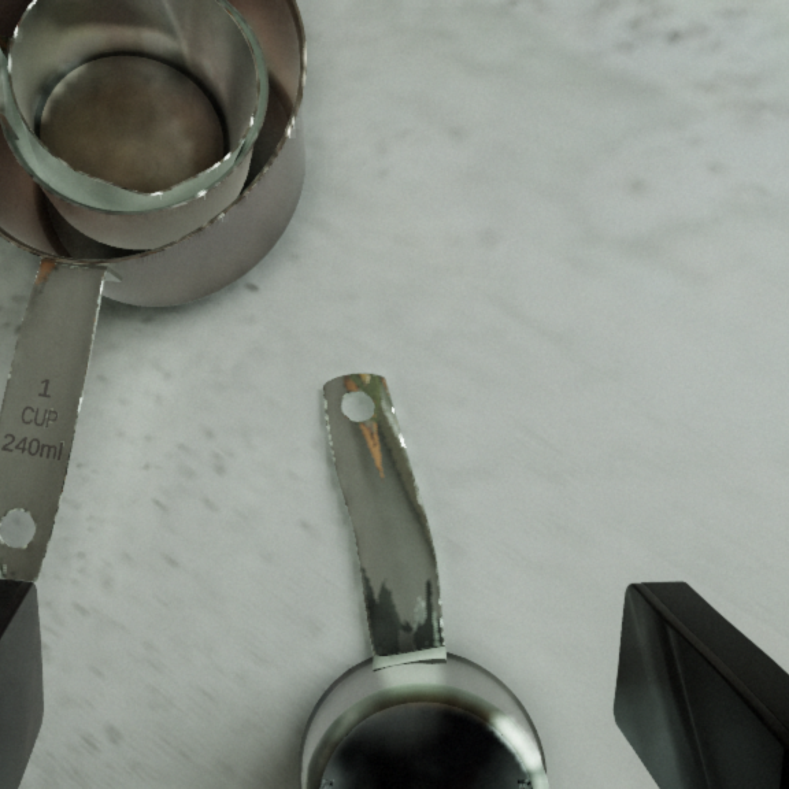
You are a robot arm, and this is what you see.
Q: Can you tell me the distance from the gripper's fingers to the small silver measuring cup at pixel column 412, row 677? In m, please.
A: Approximately 0.062m
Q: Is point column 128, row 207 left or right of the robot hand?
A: Left
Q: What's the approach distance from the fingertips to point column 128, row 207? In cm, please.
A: Approximately 8.7cm
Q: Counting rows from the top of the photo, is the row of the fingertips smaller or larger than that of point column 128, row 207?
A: Larger
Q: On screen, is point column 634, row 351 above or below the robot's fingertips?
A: Above
